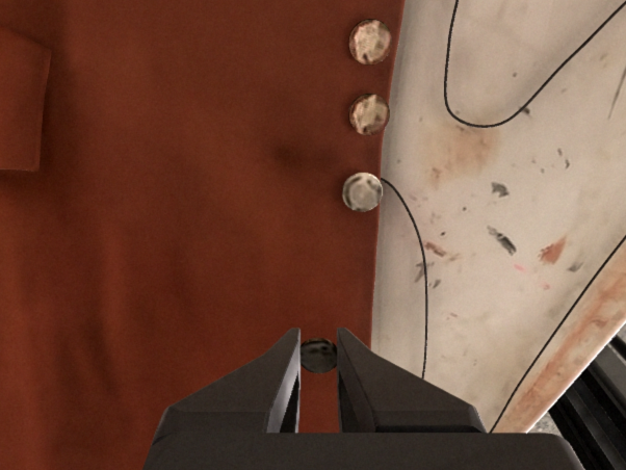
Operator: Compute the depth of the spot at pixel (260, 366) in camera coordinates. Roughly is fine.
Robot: 12 cm
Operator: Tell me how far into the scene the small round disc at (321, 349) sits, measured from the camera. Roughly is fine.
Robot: 16 cm
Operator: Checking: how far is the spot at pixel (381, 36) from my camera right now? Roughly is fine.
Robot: 16 cm
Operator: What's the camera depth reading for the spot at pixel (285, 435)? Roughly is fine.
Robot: 9 cm
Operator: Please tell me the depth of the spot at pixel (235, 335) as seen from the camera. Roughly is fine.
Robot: 21 cm
